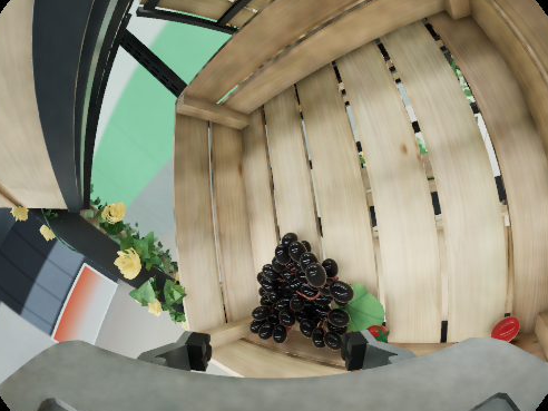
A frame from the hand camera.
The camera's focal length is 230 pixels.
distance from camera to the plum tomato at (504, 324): 4.4 inches
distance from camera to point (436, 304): 7.1 inches
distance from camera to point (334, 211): 10.8 inches
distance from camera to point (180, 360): 3.6 inches
